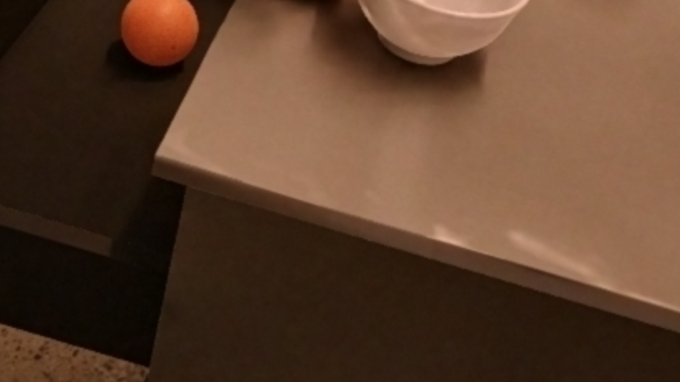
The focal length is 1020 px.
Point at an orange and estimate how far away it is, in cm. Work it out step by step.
Location: (155, 28)
Opposite edges: (121, 27), (198, 27)
Apparent span = 198 - 121 = 77 px
Real span ~ 7.4 cm
Depth = focal length * real span / apparent span = 1020 * 7.4 / 77 = 98.0 cm
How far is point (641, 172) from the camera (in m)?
0.693
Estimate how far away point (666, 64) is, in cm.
81.3
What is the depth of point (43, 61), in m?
1.007
